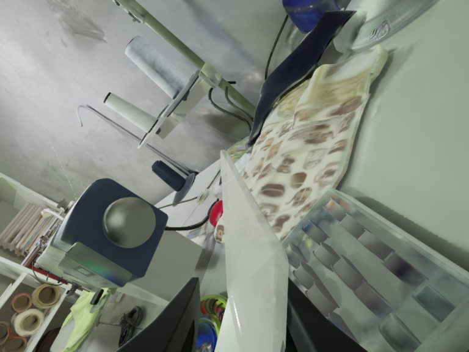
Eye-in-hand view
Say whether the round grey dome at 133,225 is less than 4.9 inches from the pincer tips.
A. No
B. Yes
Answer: A. No
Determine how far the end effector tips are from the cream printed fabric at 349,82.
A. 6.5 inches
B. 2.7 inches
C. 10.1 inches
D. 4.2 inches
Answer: C. 10.1 inches
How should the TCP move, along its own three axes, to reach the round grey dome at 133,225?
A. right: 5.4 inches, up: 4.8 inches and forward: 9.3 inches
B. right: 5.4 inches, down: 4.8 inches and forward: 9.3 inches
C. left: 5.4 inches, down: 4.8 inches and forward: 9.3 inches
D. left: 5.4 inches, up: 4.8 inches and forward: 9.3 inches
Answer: C. left: 5.4 inches, down: 4.8 inches and forward: 9.3 inches
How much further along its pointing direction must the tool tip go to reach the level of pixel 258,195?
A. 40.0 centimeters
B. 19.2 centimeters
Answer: B. 19.2 centimeters
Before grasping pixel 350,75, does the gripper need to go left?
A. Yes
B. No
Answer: B. No
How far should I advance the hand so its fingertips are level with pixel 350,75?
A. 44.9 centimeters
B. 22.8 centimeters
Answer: B. 22.8 centimeters
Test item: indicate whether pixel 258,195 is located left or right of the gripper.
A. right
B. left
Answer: A. right
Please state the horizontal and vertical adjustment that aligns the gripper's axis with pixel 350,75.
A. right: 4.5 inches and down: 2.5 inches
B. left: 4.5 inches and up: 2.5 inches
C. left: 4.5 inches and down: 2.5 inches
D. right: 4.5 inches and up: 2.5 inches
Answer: D. right: 4.5 inches and up: 2.5 inches
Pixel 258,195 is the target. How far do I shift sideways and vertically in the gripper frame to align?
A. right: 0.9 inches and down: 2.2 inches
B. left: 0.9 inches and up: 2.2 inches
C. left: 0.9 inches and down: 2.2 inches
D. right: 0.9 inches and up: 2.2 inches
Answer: A. right: 0.9 inches and down: 2.2 inches
